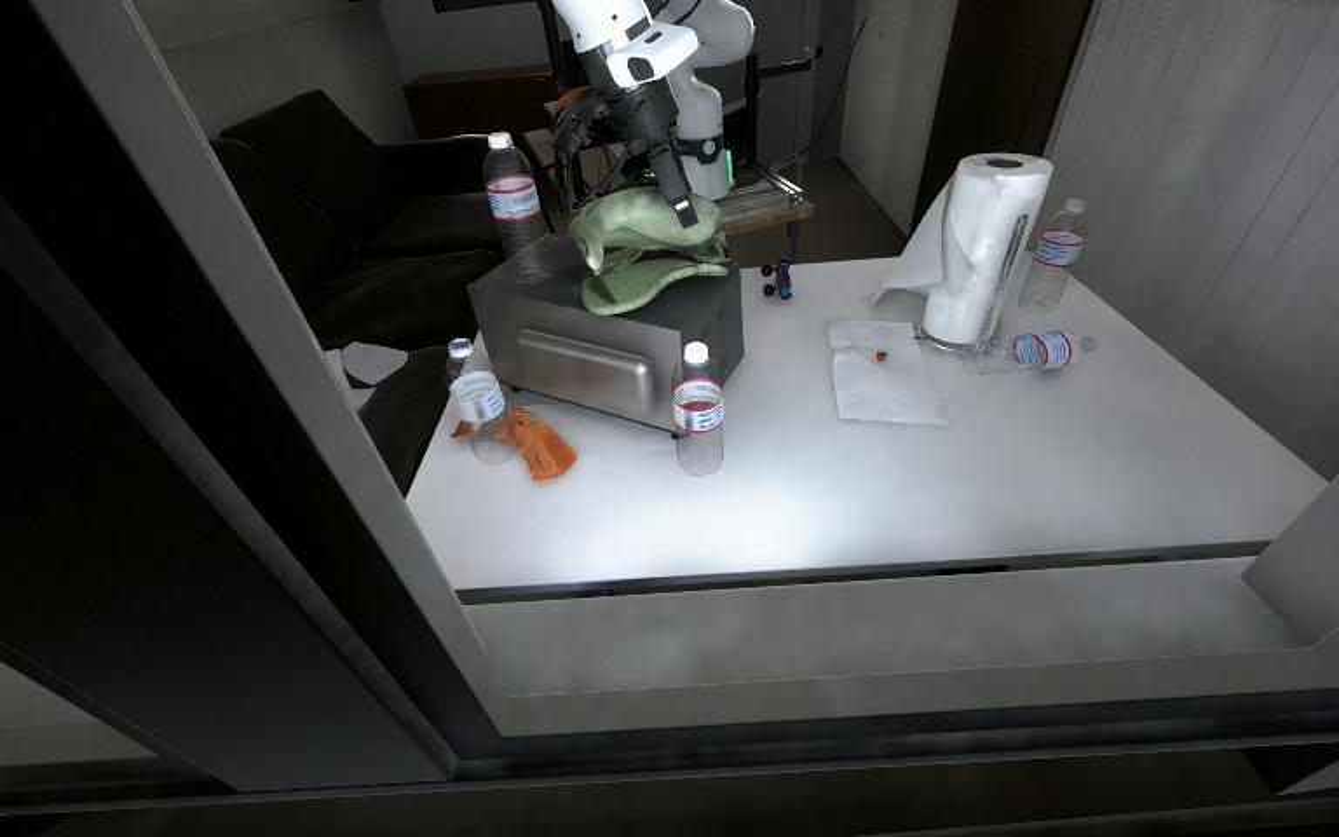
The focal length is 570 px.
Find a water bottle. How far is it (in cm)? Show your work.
Pixel: (523, 206)
Opposite edges: (500, 148), (536, 282)
Size in pixels = sqrt((536 - 500)**2 + (282 - 148)**2) = 139 px
Physical size ~ 17.7 cm
Depth = focal length * physical size / size in pixels = 570 * 17.7 / 139 = 72.6 cm
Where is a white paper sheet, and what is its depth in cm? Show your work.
Pixel: (909, 389)
Opposite edges: (833, 373), (929, 373)
Size in pixels = 929 - 833 = 96 px
Physical size ~ 15.5 cm
Depth = focal length * physical size / size in pixels = 570 * 15.5 / 96 = 92.0 cm
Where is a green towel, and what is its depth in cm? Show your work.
Pixel: (625, 292)
Opposite edges: (635, 188), (660, 290)
Size in pixels = sqrt((660 - 635)**2 + (290 - 188)**2) = 105 px
Physical size ~ 13.0 cm
Depth = focal length * physical size / size in pixels = 570 * 13.0 / 105 = 70.6 cm
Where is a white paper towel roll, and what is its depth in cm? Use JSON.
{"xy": [961, 285], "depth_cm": 90.6}
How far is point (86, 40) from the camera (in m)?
0.169
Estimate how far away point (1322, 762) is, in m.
0.524
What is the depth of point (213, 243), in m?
0.211
